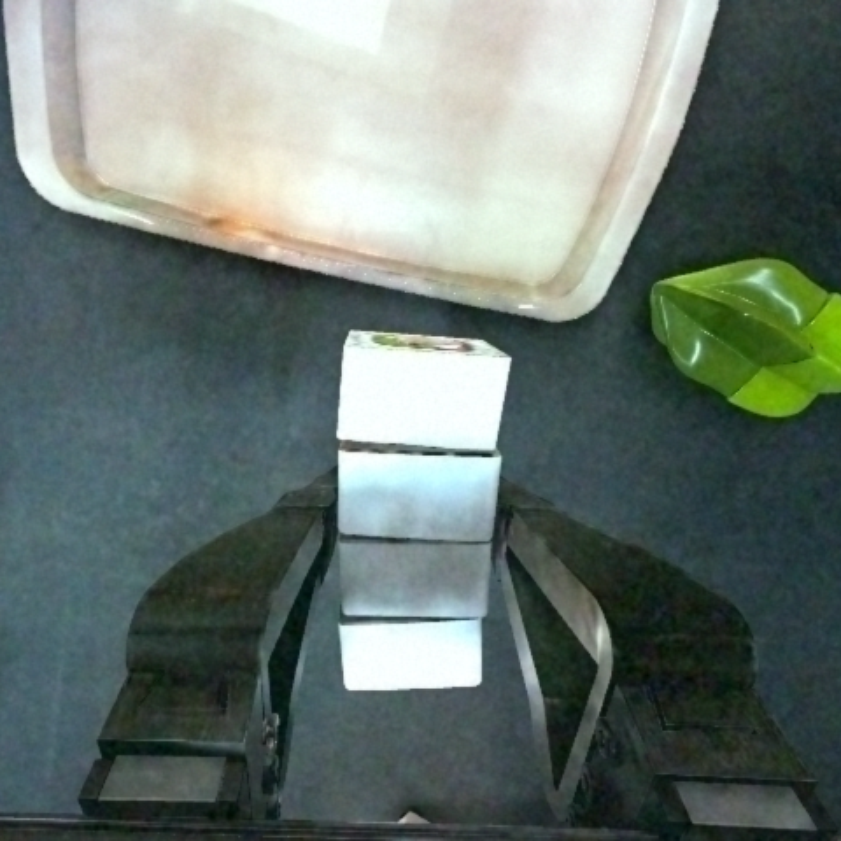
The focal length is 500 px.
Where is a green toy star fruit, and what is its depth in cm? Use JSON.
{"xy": [764, 395], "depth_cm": 18.1}
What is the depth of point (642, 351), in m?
0.203
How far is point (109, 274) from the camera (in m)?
0.194
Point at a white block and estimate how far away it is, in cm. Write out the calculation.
Pixel: (410, 563)
Opposite edges: (340, 573), (488, 580)
Apparent size = √((488 - 340)² + (580 - 573)²) = 148 px
Physical size ≈ 3.6 cm
Distance from the camera = focal length × physical size / apparent size = 500 × 3.6 / 148 = 12.2 cm
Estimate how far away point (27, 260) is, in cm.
19.3
